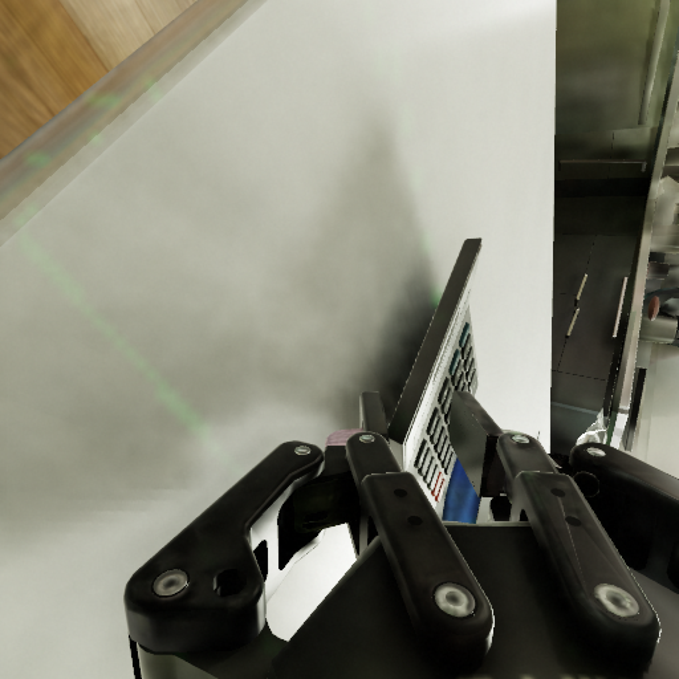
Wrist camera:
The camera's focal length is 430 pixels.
Operator: Of the point at (44, 349) and the point at (121, 72), which is a longer way from the camera? Answer in JSON.
Robot: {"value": "point at (121, 72)"}
Operator: need distance the point at (44, 349) to the point at (301, 639)
In mm, please. Answer in JSON.
Robot: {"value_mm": 66}
Operator: Tell me the distance from the viewpoint to the point at (198, 127). In mm, please. Answer in JSON.
Robot: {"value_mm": 96}
